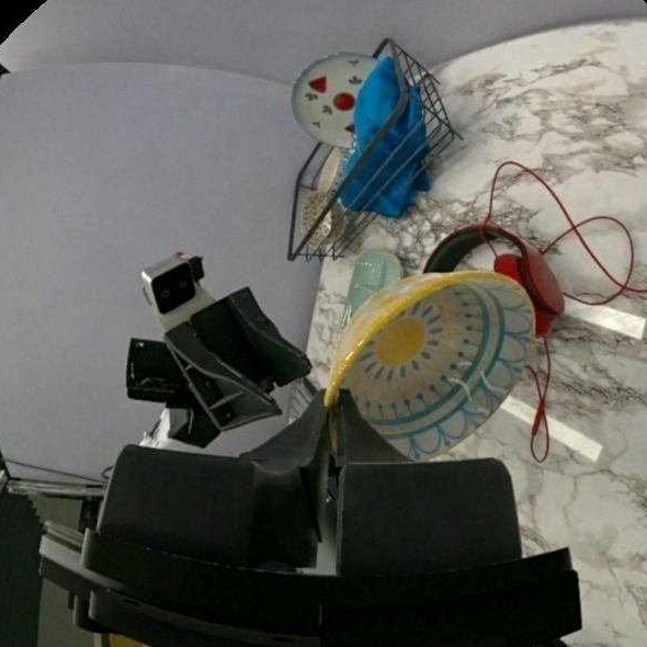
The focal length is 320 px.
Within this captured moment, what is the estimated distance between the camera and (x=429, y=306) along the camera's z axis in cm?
17.1

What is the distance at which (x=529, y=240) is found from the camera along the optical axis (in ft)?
0.975

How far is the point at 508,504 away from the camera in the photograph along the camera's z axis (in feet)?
0.091

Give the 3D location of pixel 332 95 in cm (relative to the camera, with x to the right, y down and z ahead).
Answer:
(0.9, -40.5, 47.5)

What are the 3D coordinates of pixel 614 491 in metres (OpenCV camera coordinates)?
(0.265, 0.145, 0.176)

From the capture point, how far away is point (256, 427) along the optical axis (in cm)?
85.4

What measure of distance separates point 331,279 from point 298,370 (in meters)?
0.492

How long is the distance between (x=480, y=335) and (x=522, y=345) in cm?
2.7

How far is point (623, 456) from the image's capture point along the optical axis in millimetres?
178

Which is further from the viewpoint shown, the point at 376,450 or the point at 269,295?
the point at 269,295

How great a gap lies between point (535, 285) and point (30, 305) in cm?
92.4

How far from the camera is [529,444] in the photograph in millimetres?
274

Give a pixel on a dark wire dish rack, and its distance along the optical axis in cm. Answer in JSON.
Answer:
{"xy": [399, 108], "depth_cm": 29.9}

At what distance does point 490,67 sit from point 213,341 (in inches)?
20.61

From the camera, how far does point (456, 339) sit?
0.185 meters

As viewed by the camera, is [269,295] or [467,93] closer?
[467,93]

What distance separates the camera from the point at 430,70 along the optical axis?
1.446ft

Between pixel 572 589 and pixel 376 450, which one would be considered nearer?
pixel 572 589
